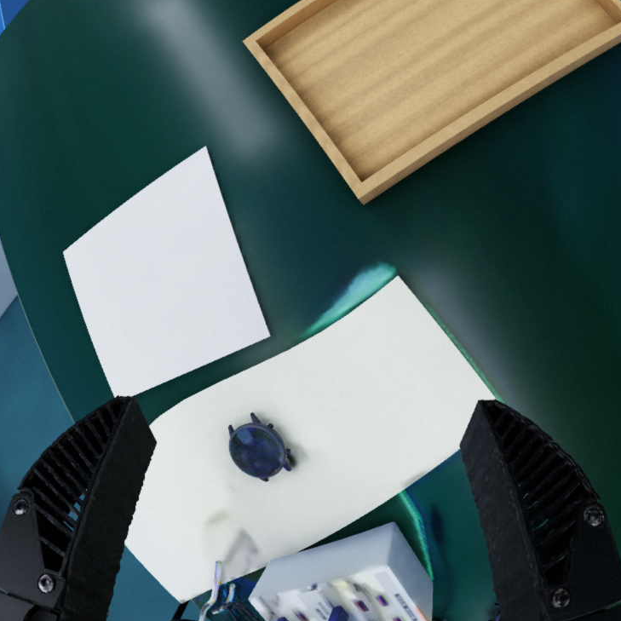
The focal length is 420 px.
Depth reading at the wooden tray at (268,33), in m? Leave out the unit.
0.271
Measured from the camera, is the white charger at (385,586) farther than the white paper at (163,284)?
No.
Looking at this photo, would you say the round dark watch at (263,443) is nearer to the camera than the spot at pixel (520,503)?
No.
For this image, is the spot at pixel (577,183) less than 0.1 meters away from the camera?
No.
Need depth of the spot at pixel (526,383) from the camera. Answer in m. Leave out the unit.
0.268
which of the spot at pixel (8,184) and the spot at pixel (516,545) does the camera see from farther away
spot at pixel (8,184)
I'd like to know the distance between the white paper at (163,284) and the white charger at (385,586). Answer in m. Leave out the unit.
0.290
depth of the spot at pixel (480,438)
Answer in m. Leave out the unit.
0.115
